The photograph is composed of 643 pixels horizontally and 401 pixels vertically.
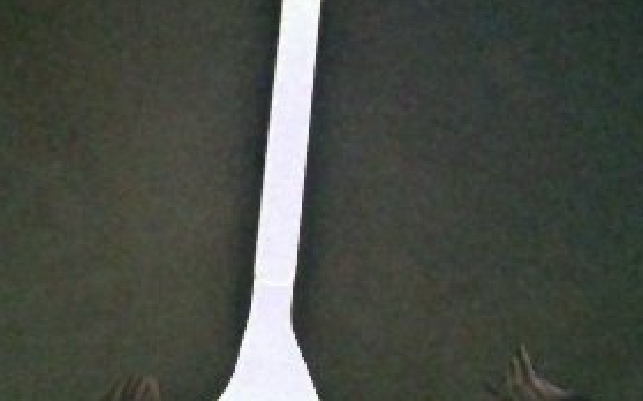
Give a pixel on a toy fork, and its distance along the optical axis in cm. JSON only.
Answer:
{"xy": [273, 390], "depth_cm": 17.4}

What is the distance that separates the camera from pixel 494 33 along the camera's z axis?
0.194m

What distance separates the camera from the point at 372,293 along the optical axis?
0.599 feet

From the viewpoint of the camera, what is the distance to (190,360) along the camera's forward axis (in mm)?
179

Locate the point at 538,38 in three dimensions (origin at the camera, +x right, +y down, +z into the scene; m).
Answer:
(0.033, -0.025, 0.194)

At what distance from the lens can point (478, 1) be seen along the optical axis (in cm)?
19.6

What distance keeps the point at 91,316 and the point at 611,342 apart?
0.244 ft

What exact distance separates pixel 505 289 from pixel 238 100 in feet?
0.159

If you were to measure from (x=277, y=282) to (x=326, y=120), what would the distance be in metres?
0.029

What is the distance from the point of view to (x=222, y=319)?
181 mm

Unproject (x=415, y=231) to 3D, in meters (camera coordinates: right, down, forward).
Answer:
(0.014, 0.005, 0.185)

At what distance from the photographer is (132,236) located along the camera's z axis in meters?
0.183

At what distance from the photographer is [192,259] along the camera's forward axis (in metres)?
0.183

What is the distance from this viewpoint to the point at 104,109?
0.188 m
